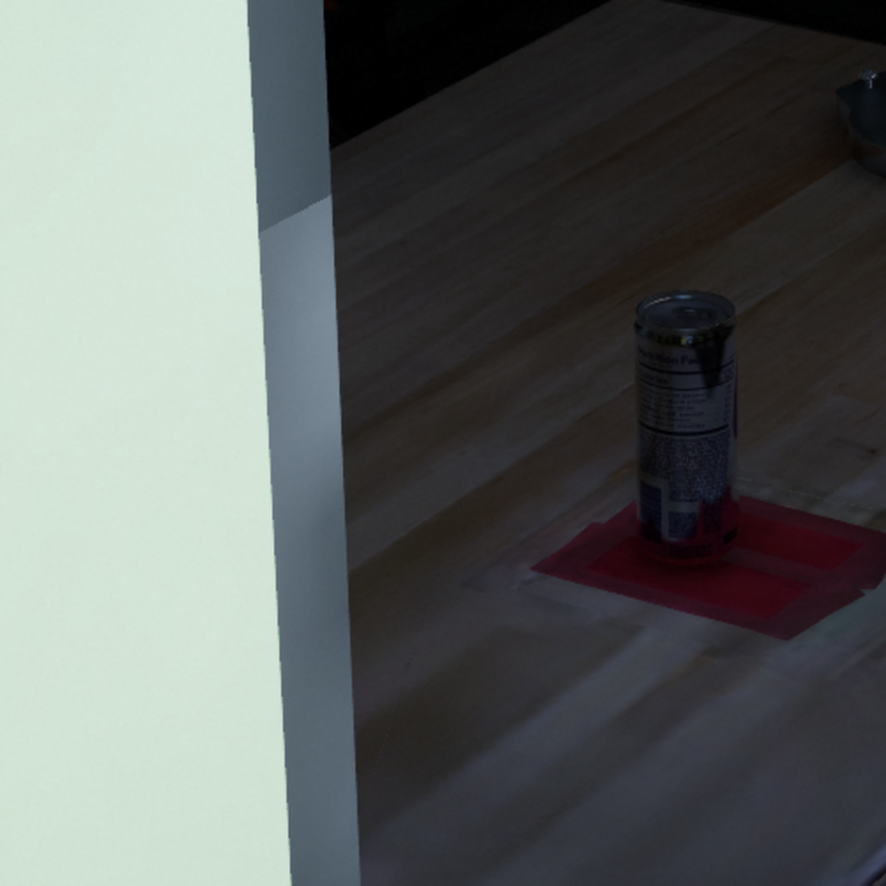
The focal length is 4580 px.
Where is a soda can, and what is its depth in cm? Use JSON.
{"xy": [688, 352], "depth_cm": 230.8}
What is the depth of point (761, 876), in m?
2.083
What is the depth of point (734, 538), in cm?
236.9
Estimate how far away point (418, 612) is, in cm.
232.6
